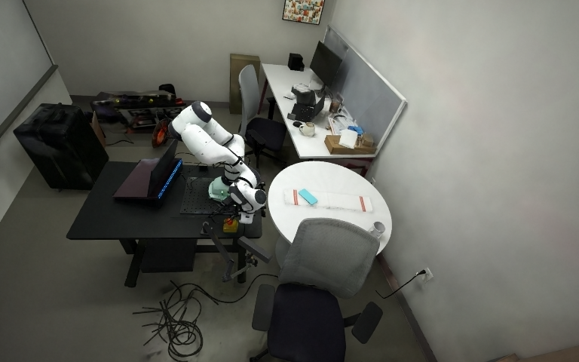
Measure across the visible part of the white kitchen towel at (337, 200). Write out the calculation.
Real size ≈ 65.8 cm
Endpoints: (284, 196), (371, 204)
Size in the image = sqrt((371 - 284)^2 + (204 - 196)^2) = 87 px
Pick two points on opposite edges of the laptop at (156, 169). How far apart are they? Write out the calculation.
Real size ≈ 40.7 cm
Endpoints: (134, 198), (177, 143)
Size in the image = sqrt((177 - 134)^2 + (198 - 143)^2) = 70 px
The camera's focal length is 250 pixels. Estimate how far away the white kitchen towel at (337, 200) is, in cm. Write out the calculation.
Distance = focal length * real size / size in the image = 250 * 65.8 / 87 = 189.1 cm
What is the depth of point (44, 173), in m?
2.169
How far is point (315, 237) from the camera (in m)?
1.376
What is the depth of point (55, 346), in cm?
159.3
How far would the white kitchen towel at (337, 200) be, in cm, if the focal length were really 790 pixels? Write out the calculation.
Distance = focal length * real size / size in the image = 790 * 65.8 / 87 = 597.5 cm
